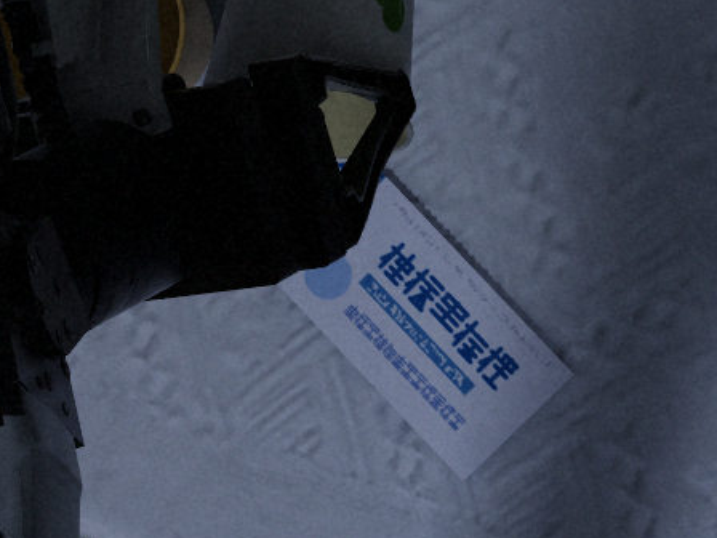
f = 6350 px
Q1. The surface at (407,128) — depth in m? A rough figure will do.
A1. about 2.0 meters

Q2. Determine the distance from the surface at (180,276) to the surface at (186,32). In m, please. A rough figure will do.
A2. about 0.2 meters

Q3. Tell me how far it is between the surface at (200,244) and the surface at (407,128). In m, please. A rough figure will do.
A3. about 0.1 meters

Q4. distance from camera to the surface at (348,44) in m? A rough figure will do.
A4. about 2.0 meters

Q5. I want to know how far the surface at (186,32) is from the camera. In m, please. A rough figure will do.
A5. about 2.1 meters

